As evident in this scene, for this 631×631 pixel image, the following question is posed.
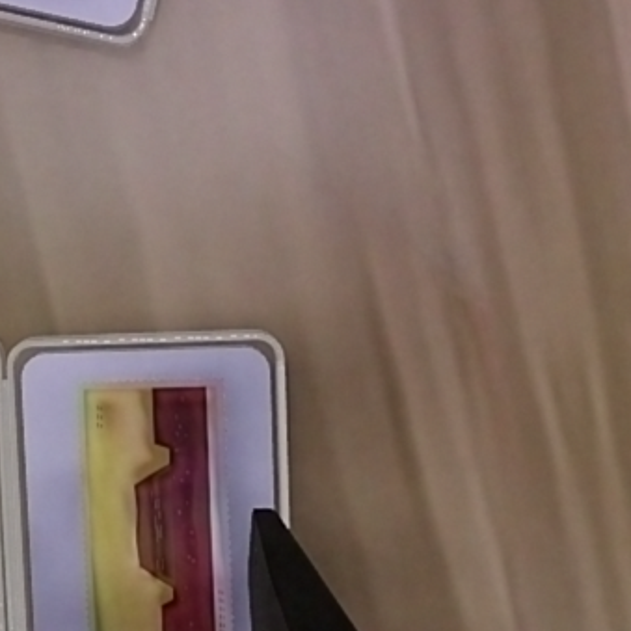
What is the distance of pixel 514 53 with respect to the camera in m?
0.152

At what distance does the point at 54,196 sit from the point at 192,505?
0.230 feet

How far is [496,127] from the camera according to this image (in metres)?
0.154

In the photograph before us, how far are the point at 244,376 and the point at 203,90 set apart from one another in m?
0.060

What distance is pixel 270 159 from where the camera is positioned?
0.146 meters

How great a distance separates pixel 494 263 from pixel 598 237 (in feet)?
0.072

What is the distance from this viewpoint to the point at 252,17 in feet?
0.463

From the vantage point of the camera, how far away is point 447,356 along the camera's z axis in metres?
0.159

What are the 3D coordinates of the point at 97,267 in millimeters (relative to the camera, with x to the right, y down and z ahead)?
(-47, -10, 143)

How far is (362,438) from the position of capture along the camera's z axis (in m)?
0.158

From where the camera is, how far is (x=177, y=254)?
145 millimetres

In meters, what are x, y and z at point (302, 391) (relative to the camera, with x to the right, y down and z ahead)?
(-0.004, 0.016, 0.154)

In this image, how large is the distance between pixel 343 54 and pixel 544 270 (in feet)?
0.202

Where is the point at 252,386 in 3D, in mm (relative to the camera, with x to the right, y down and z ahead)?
(-14, 14, 147)

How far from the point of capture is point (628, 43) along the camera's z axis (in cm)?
15.6

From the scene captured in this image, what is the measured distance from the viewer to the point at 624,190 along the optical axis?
161 mm

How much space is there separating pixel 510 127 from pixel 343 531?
0.092 meters

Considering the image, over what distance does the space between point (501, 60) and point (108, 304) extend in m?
0.096
